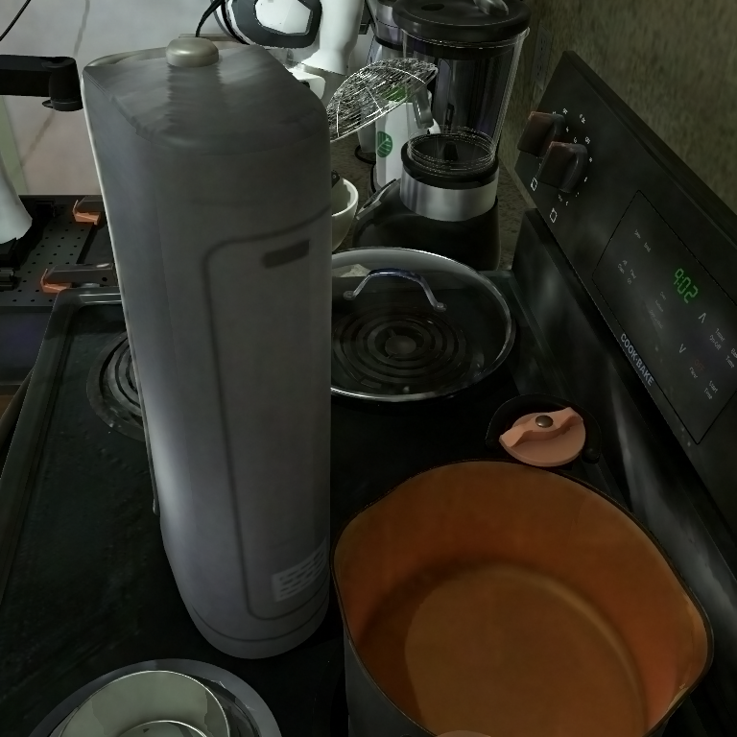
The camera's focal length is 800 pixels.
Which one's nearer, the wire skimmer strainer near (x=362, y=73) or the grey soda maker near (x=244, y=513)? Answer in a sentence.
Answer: In the comparison between the wire skimmer strainer near (x=362, y=73) and the grey soda maker near (x=244, y=513), the closer to the camera is the grey soda maker.
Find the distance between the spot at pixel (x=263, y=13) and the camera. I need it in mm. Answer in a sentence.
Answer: From the viewpoint of this photo, the spot at pixel (x=263, y=13) is 990mm away.
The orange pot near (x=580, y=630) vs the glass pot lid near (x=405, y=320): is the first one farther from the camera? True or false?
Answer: false
